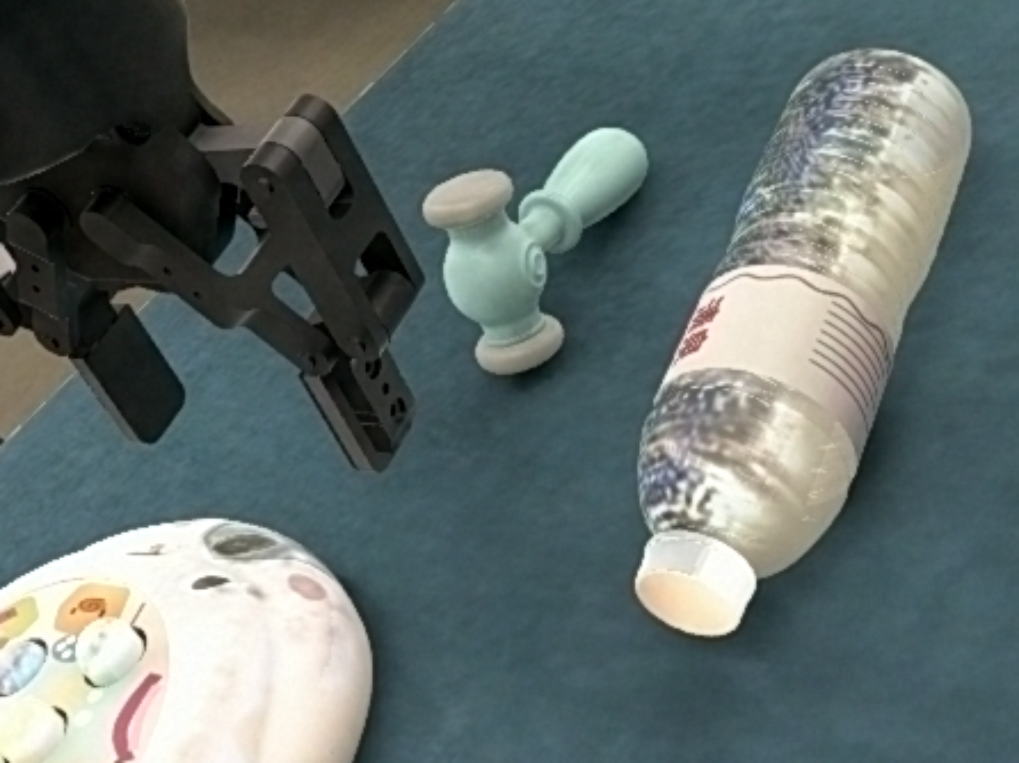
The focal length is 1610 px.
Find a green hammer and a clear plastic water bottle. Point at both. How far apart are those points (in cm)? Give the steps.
Green hammer: pixel (588, 181), depth: about 63.6 cm
Clear plastic water bottle: pixel (887, 129), depth: about 52.0 cm
Gap across the image: about 7.7 cm
Depth gap = 63.6 - 52.0 = 11.6 cm
Distance = sqrt(gap across the image^2 + depth gap^2) = sqrt(7.7^2 + 11.6^2) = 13.9 cm
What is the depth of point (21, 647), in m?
0.55
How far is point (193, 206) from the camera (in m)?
0.37
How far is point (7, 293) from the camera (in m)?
0.45
